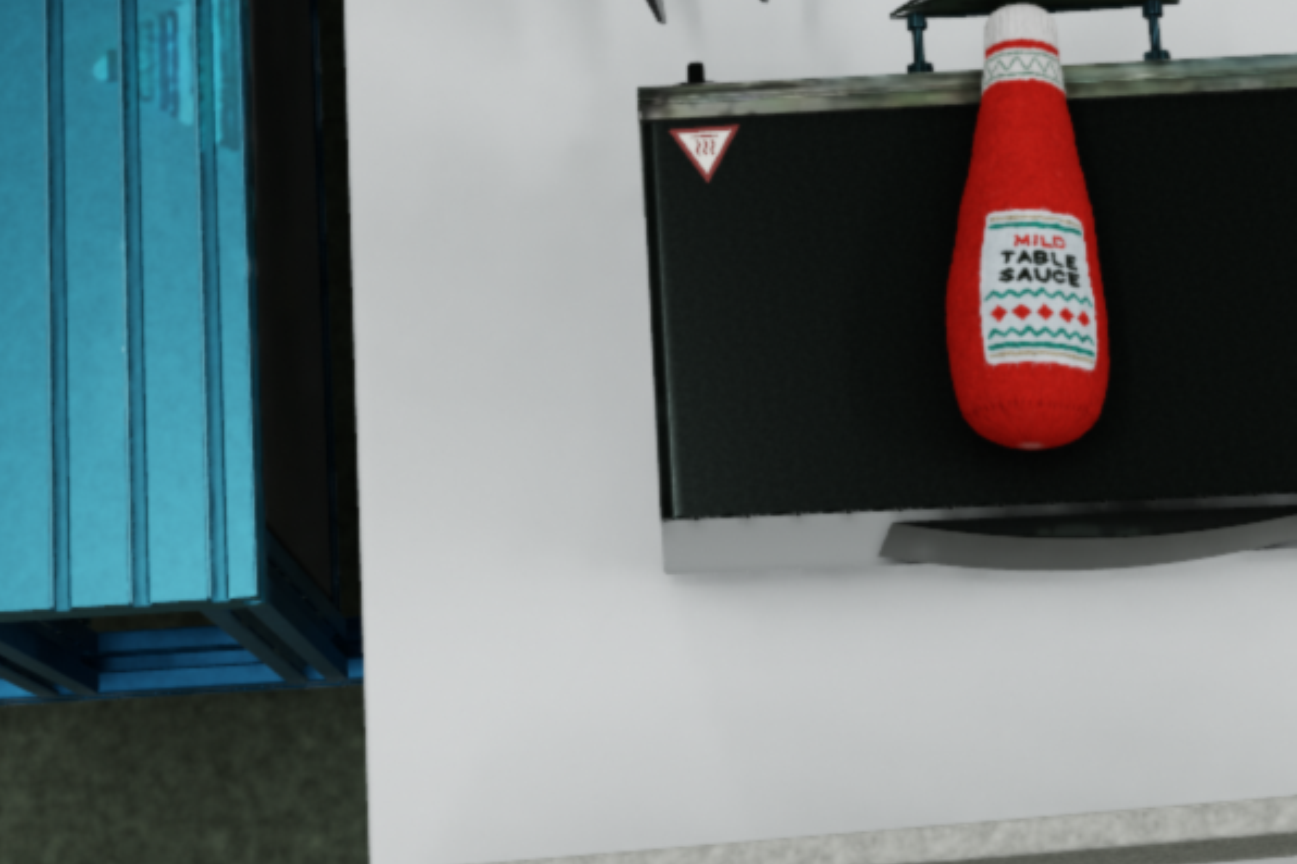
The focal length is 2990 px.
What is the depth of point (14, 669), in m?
2.006
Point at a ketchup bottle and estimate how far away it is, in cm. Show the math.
Location: (1006, 323)
Opposite edges: (1009, 4), (1033, 450)
Apparent size = √((1033 - 1009)² + (450 - 4)²) = 447 px
True size ≈ 22.8 cm
Distance from the camera = focal length × true size / apparent size = 2990 × 22.8 / 447 = 152.5 cm
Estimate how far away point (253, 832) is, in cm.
222.3
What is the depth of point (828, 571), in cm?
166.7
